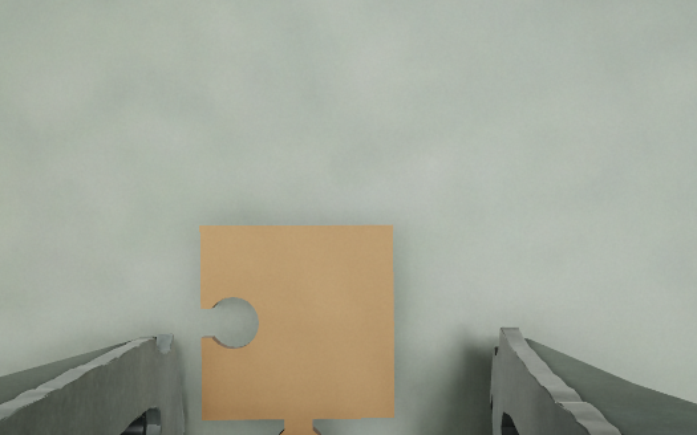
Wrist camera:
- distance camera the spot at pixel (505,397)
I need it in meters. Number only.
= 0.104
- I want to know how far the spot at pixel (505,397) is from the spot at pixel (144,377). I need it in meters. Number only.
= 0.046
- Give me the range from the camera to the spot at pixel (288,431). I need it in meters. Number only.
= 0.128
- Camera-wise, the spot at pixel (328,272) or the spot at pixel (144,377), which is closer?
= spot at pixel (144,377)
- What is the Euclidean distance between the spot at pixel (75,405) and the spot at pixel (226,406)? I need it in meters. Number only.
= 0.046
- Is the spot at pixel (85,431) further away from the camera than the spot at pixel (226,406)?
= no
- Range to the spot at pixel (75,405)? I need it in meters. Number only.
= 0.084
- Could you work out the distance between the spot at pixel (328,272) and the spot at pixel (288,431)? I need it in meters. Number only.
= 0.026
